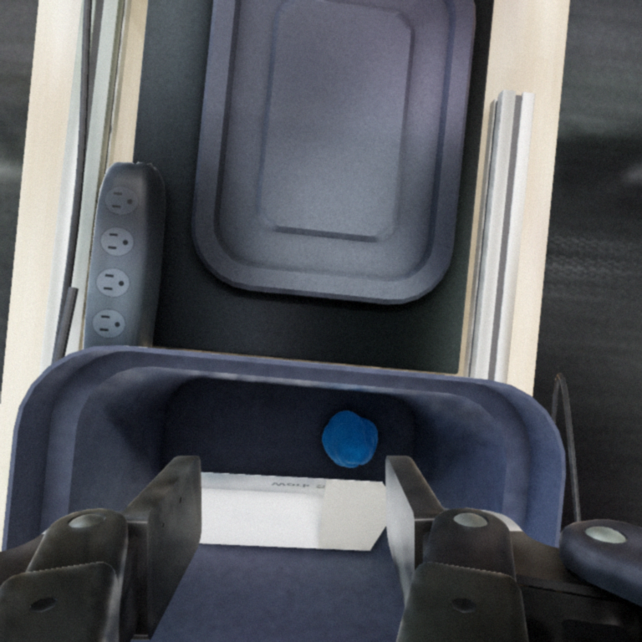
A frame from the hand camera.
Which is farther from the spot the photo was taken from, the power strip at (137, 269) or point (182, 443)? point (182, 443)
Would you say point (22, 479) or point (422, 99) is farther from the camera? point (422, 99)
Which one is more in the foreground, point (160, 360) or point (123, 619)? point (123, 619)
